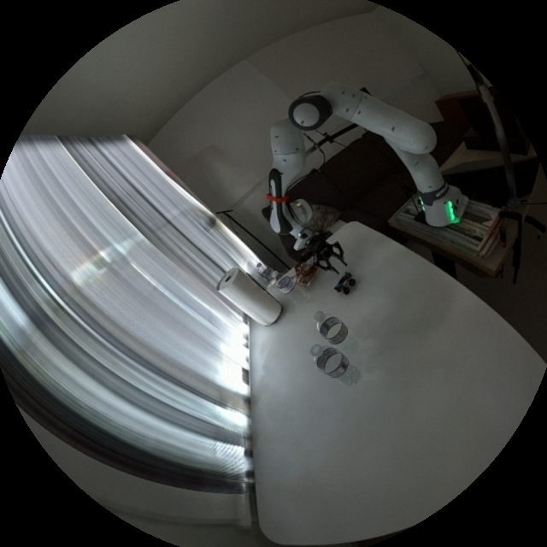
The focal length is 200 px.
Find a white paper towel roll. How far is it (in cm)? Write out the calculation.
Location: (268, 308)
Edges: (224, 275), (276, 319)
Apparent size = sqrt((276 - 224)**2 + (319 - 275)**2) = 68 px
True size ~ 30.4 cm
Distance = focal length * true size / apparent size = 200 * 30.4 / 68 = 89.4 cm
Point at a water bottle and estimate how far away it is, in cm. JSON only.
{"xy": [298, 294], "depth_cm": 80.8}
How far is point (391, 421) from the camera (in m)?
0.304
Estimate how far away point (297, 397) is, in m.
0.531
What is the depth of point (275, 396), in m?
0.591
